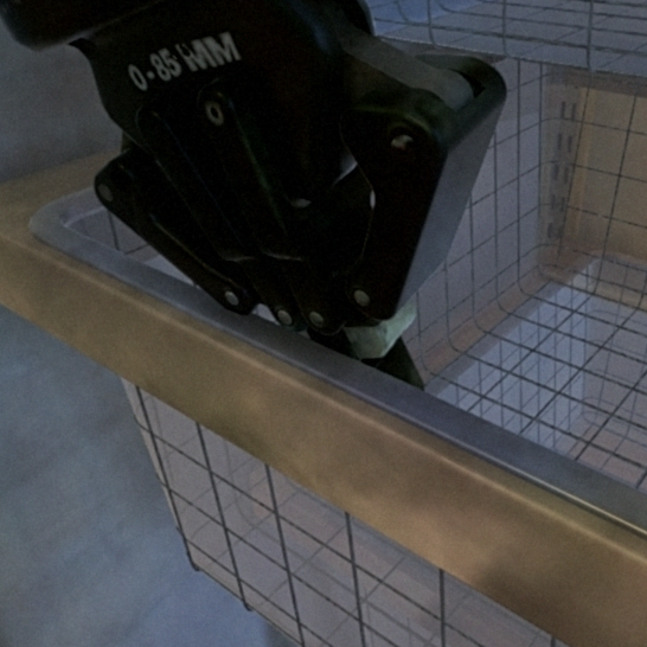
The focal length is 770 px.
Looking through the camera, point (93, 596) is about 50.5 cm away.
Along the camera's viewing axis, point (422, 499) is 17.8 cm out.
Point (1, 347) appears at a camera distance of 39.4 cm.
